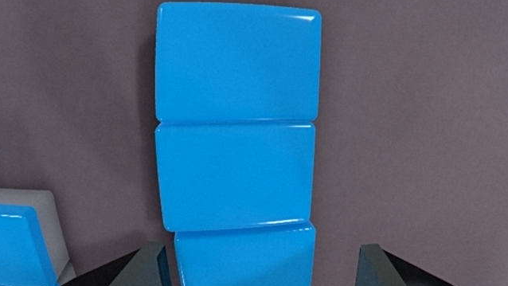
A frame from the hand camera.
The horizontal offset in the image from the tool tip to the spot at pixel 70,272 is 9.1 cm to the left.
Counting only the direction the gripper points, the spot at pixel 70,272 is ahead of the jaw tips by 0.5 cm.
